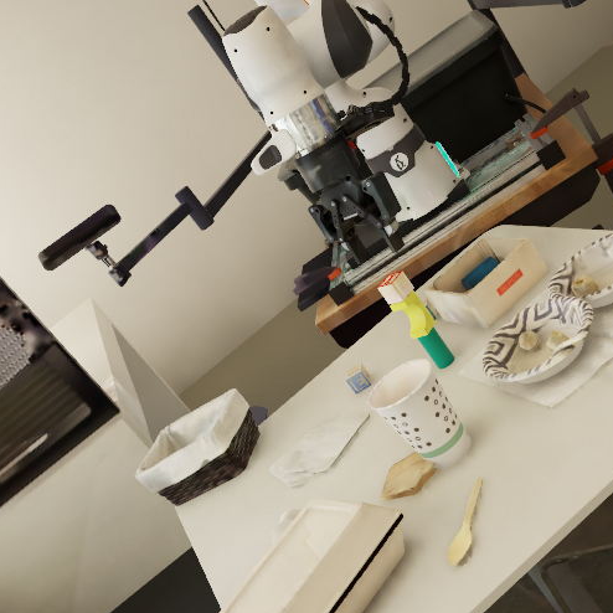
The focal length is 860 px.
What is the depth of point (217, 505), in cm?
134.5
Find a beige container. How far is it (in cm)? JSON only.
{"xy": [328, 595], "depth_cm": 86.2}
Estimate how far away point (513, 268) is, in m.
1.25
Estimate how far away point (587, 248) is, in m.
1.17
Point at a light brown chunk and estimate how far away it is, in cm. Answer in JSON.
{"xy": [412, 474], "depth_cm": 102.7}
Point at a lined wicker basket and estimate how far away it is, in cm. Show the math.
Location: (190, 465)
Edge pixels: (142, 484), (255, 420)
Apparent size = √((255 - 142)² + (484 - 420)²) = 130 px
Real size ≈ 21.2 cm
Depth = focal length · real size / apparent size = 860 · 21.2 / 130 = 140.2 cm
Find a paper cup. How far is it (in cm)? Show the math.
Location: (438, 426)
Edge pixels: (388, 372), (467, 451)
Apparent size = √((467 - 388)² + (451 - 372)²) = 112 px
Real size ≈ 13.3 cm
Depth = focal length · real size / apparent size = 860 · 13.3 / 112 = 102.1 cm
